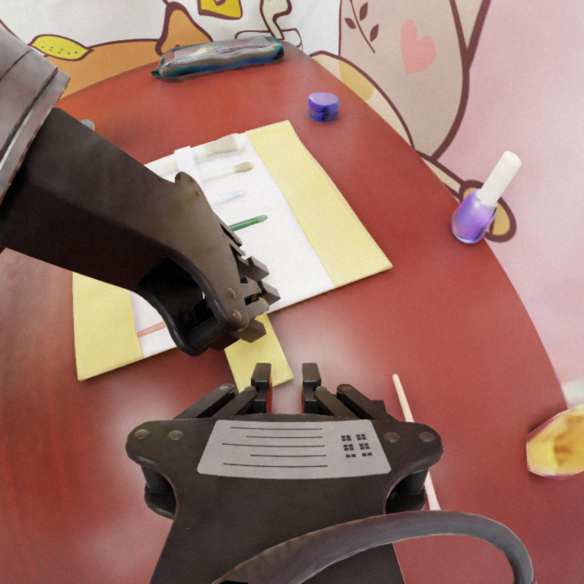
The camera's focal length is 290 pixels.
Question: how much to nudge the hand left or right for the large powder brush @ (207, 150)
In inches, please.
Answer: Left 2.9 inches

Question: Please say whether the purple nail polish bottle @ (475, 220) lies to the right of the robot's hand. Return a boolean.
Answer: True

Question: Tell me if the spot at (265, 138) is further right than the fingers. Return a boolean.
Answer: False

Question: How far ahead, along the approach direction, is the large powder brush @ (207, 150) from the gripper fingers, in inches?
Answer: ~4.7 inches

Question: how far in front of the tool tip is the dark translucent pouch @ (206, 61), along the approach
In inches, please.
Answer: ~9.8 inches

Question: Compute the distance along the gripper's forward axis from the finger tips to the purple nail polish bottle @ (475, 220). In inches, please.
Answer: ~2.5 inches

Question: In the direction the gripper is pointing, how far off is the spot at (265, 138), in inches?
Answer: ~5.8 inches

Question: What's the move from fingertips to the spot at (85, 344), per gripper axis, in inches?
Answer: Left 5.3 inches, then up 0.2 inches, then forward 0.9 inches

